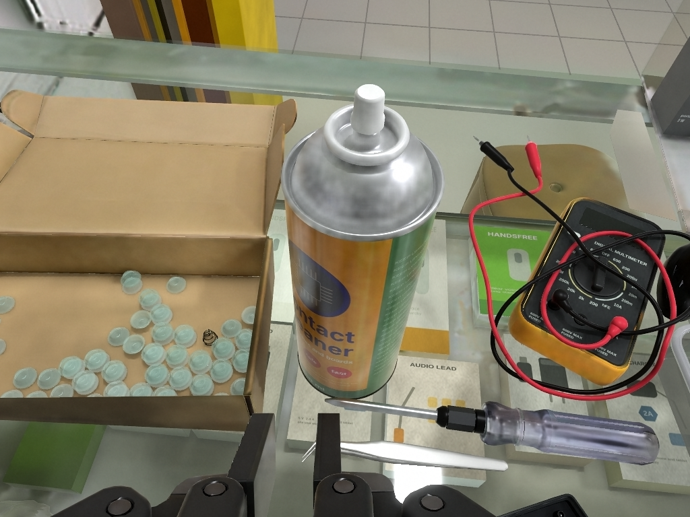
Looking through the camera, point (647,288) is about 0.32m away.
Looking through the camera, the silver tweezers located at (393,451) is about 0.28m away.
Looking through the camera, point (377,97) is about 0.17m away.
Looking through the camera, point (97,401) is about 0.26m away.
Looking through the camera, point (220,510) is about 0.10m away.
Looking through the camera, point (406,166) is about 0.18m away.
